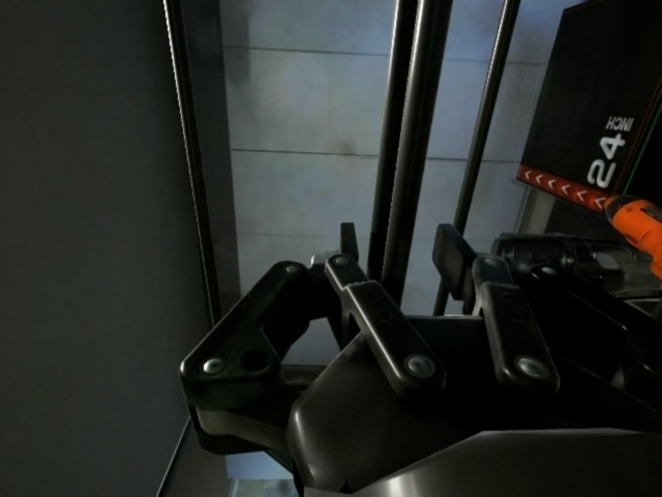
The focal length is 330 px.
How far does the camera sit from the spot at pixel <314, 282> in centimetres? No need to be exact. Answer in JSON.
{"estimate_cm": 12}
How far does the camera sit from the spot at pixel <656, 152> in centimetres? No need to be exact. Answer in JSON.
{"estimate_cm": 110}
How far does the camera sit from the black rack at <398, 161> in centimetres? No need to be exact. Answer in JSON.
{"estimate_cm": 11}
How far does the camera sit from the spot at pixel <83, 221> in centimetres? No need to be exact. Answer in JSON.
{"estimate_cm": 164}
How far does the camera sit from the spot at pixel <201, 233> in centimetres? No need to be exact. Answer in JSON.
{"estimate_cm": 25}
